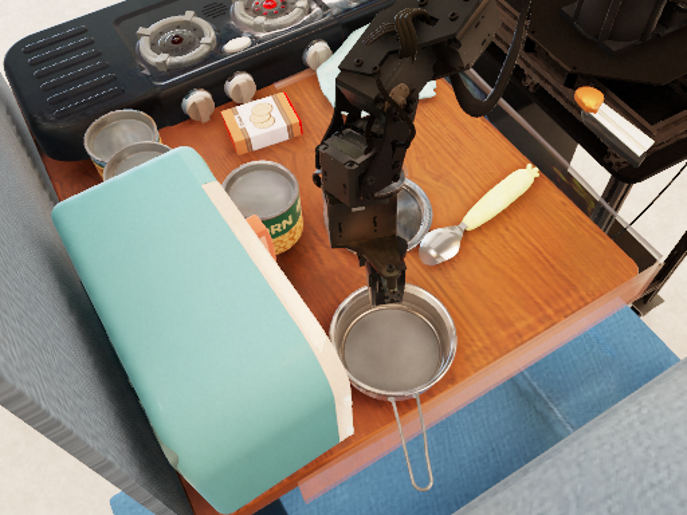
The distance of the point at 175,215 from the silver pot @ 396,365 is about 0.21 m.
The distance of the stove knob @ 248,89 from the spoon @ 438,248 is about 0.27 m.
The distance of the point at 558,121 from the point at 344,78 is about 0.43 m.
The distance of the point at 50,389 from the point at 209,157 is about 0.40 m.
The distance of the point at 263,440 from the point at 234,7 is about 0.52 m.
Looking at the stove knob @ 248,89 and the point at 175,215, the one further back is the stove knob @ 248,89.
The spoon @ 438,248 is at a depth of 0.54 m.
